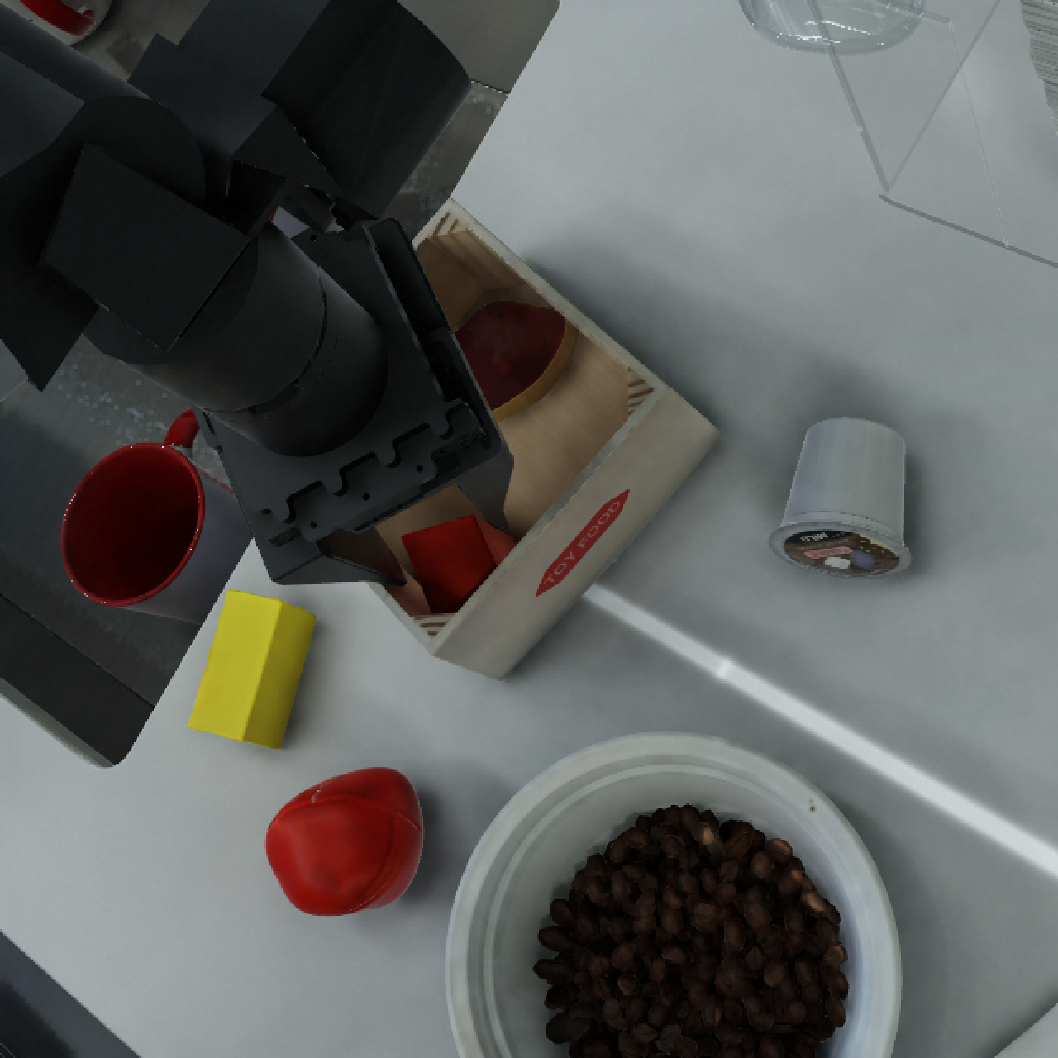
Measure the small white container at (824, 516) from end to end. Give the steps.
Real size ≈ 5.9 cm
Edges: (839, 418), (839, 576)
Size in pixels = 576 - 418 = 158 px
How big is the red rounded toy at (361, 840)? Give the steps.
Real size ≈ 6.0 cm
Edges: (269, 863), (423, 825)
Size in pixels = √((423 - 269)² + (863 - 825)²) = 159 px
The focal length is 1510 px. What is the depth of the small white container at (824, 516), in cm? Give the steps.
Distance from the camera = focal length × real size / size in pixels = 1510 × 5.9 / 158 = 56.4 cm
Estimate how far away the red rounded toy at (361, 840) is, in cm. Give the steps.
Distance from the camera = focal length × real size / size in pixels = 1510 × 6.0 / 159 = 57.0 cm
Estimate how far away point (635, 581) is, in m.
0.60
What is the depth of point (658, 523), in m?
0.60
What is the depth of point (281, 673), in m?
0.63
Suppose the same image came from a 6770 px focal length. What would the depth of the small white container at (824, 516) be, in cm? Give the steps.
Distance from the camera = focal length × real size / size in pixels = 6770 × 5.9 / 158 = 252.8 cm
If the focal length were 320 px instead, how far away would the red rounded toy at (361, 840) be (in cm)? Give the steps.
Distance from the camera = focal length × real size / size in pixels = 320 × 6.0 / 159 = 12.1 cm
